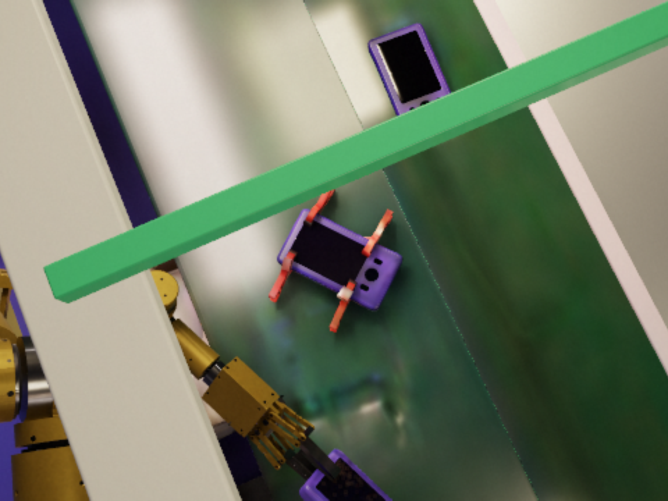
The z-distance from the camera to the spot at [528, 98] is 1.8 feet.
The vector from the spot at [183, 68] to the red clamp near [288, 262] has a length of 1.5 feet.
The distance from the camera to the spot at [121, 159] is 7.2 feet.
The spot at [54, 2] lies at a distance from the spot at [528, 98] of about 6.8 feet.
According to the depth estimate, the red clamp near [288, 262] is 4.6 feet from the camera.
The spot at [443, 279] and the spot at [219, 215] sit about 3.1 feet from each other.
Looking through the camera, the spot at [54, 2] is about 7.6 feet away.
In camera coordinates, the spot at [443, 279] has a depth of 4.7 feet.
